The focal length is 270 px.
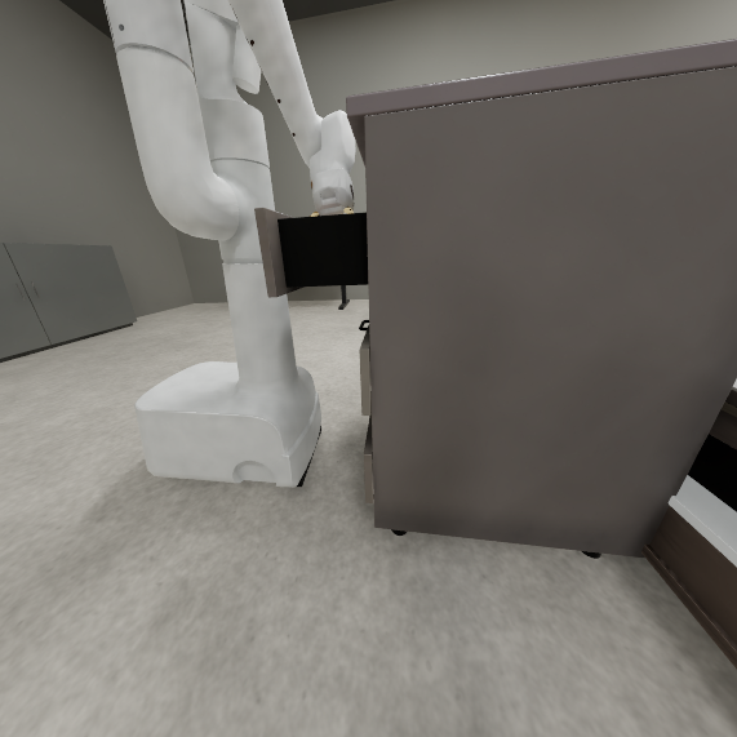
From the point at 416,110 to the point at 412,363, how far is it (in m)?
0.36

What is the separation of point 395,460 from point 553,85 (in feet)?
2.01

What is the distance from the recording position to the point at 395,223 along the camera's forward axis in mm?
394

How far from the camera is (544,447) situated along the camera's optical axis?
0.53m

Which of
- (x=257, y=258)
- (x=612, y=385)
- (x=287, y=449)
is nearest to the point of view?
(x=612, y=385)

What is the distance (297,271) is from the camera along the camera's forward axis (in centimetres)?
47.2

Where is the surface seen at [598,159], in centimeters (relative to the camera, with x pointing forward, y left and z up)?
(34.8, -28.9, 26.8)

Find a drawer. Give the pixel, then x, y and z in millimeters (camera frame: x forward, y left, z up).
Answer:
(287, 244), at (454, 150, 221)

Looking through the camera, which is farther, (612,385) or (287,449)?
(287,449)

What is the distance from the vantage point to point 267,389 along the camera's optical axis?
2.493 feet

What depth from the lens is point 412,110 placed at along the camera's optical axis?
0.34 meters

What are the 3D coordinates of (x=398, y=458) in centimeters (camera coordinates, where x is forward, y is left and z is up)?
(57.1, -5.5, -18.8)

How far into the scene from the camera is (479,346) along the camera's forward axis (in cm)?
46.0

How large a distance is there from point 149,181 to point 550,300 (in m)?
0.72

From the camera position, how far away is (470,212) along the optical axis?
1.251 feet

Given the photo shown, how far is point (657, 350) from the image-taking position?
0.44 m

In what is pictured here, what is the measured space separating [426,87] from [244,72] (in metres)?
0.47
